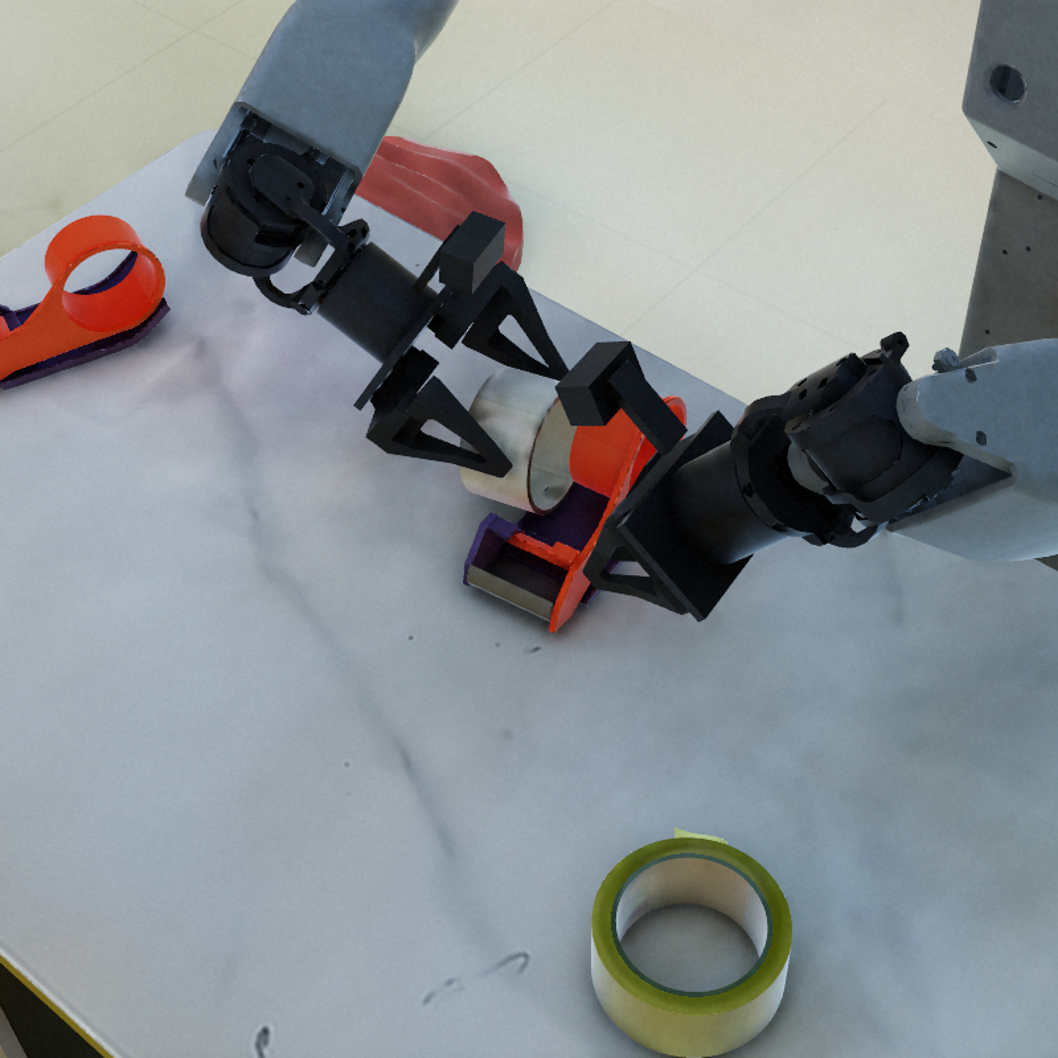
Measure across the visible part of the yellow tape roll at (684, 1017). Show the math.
Physical size ~ 10.0 cm
Edge pixels: (591, 928), (787, 960)
Size in pixels = sqrt((787 - 591)**2 + (960 - 928)**2) = 199 px
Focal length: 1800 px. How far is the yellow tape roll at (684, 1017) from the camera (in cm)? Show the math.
Distance from the camera = focal length * physical size / size in pixels = 1800 * 10.0 / 199 = 90.5 cm
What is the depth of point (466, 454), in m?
1.113
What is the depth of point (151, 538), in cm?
117.5
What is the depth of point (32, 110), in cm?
281.5
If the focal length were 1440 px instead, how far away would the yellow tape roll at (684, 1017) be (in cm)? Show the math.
Distance from the camera = focal length * physical size / size in pixels = 1440 * 10.0 / 199 = 72.4 cm
